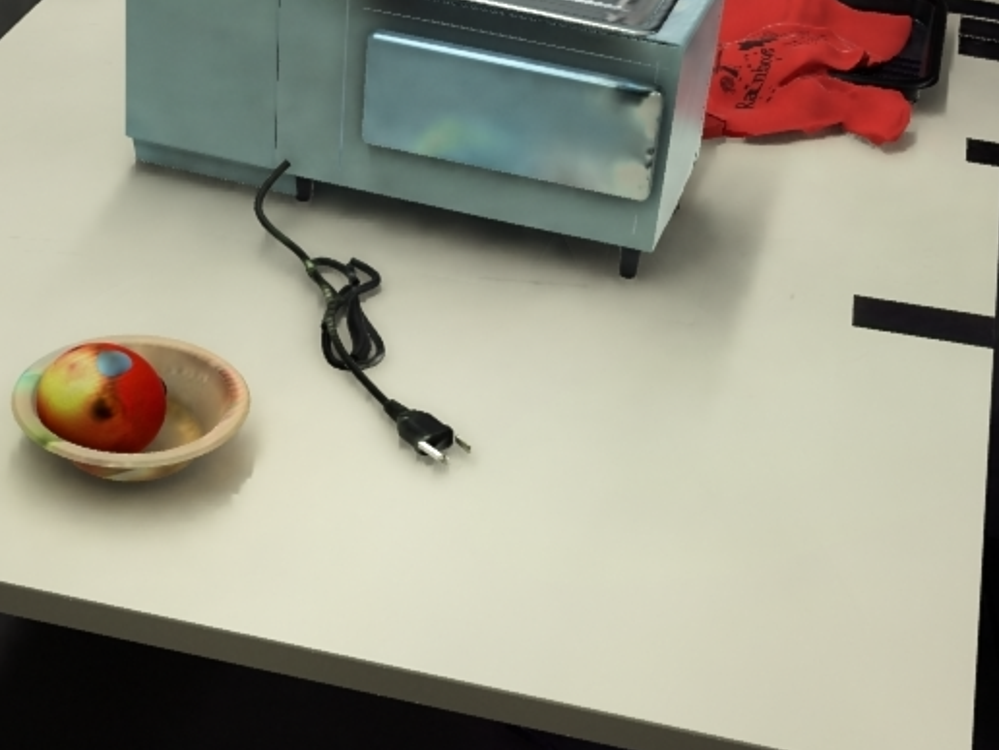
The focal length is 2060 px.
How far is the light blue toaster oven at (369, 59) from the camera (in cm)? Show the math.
Real span ≈ 46.6 cm
Edges: (125, 9), (702, 127)
Span in pixels = sqrt((702 - 125)^2 + (127 - 9)^2) = 589 px
Depth = focal length * real span / span in pixels = 2060 * 46.6 / 589 = 163.0 cm
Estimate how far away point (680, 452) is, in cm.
145.6
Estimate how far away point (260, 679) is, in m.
2.405
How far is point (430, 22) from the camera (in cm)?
156.5
